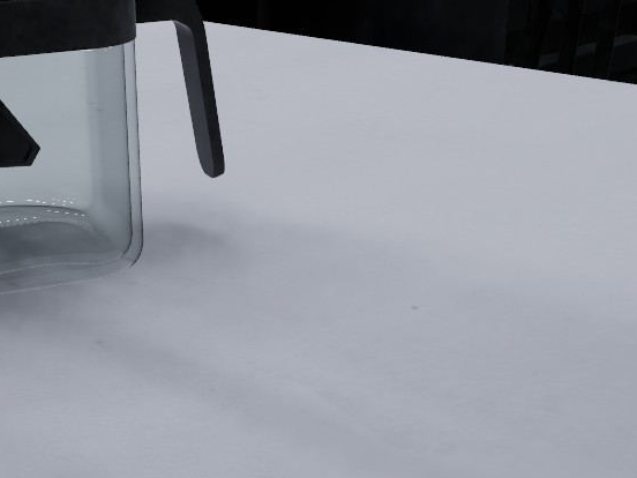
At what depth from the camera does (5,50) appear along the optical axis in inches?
14.70

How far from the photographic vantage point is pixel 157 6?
41.9 centimetres

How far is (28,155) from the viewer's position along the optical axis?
14.80 inches

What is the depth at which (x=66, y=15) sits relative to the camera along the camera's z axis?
0.378m

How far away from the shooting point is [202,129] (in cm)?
44.3

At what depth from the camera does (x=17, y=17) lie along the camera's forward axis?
0.372m

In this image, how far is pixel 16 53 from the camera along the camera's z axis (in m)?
0.375

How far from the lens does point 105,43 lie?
386 millimetres
